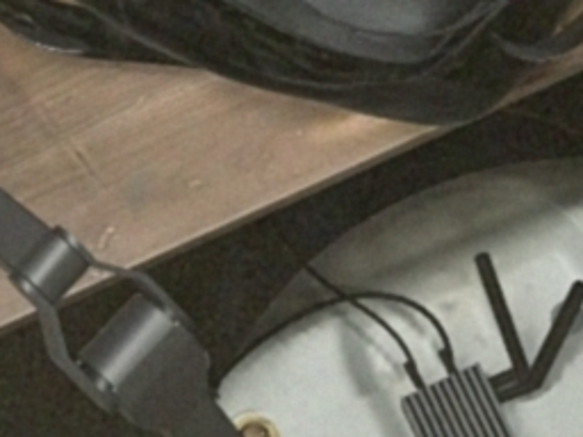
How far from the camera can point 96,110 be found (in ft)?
9.16

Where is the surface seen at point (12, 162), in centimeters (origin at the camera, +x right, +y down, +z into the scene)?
(-22.2, -4.4, 278.2)

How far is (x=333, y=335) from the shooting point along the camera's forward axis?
324.4cm

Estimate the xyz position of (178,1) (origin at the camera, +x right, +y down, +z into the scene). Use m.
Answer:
(-0.087, -0.168, 2.697)

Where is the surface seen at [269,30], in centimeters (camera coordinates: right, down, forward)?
(-1.7, -14.4, 267.9)

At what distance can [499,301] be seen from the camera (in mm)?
3191

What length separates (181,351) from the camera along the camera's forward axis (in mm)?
2375

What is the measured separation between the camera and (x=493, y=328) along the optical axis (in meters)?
3.27

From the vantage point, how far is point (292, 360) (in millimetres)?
3240

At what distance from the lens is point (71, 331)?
3.63m

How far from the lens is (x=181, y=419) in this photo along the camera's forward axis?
7.932 feet

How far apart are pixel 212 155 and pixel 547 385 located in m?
0.60

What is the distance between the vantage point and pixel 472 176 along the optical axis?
330.9 cm
